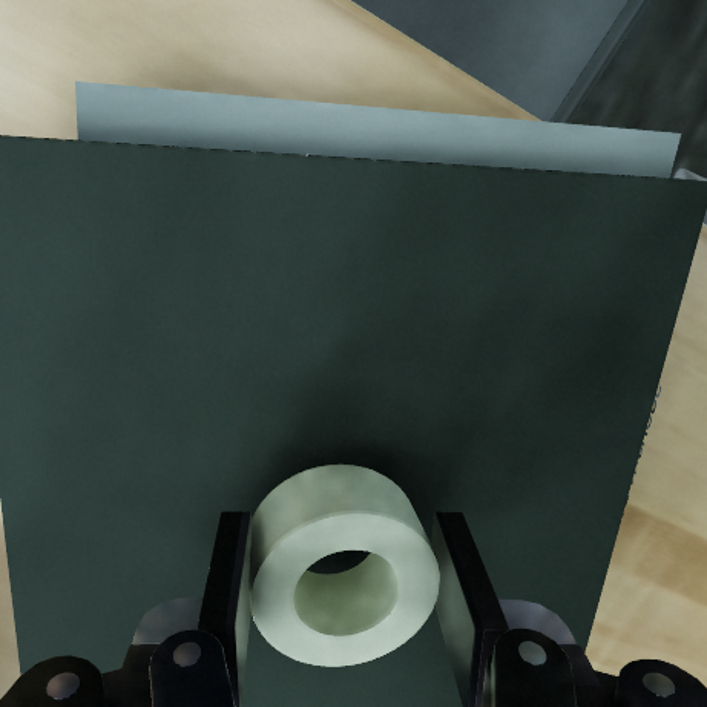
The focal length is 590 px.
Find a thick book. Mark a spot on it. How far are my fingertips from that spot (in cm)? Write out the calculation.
Where the fingertips would meet: pixel (340, 542), depth: about 14.6 cm
Thick book: pixel (134, 121), depth: about 13.7 cm
Ahead = object depth - fingertip depth = 13.7 - 14.6 = -0.9 cm
Right of the fingertips: about -4.8 cm
Down from the fingertips: about -10.0 cm
Straight-line distance = sqrt(ahead^2 + right^2 + down^2) = sqrt((-0.9)^2 + (-4.8)^2 + (-10.0)^2) = 11.1 cm
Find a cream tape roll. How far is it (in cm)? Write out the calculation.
Pixel: (361, 611)
Edge pixels: (344, 464), (344, 665)
Span in pixels = 665 - 464 = 201 px
True span: about 4.7 cm
Distance = focal length * true span / span in pixels = 590 * 4.7 / 201 = 13.8 cm
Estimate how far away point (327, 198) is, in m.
0.134
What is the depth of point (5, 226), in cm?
13.2
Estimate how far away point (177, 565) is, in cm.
16.4
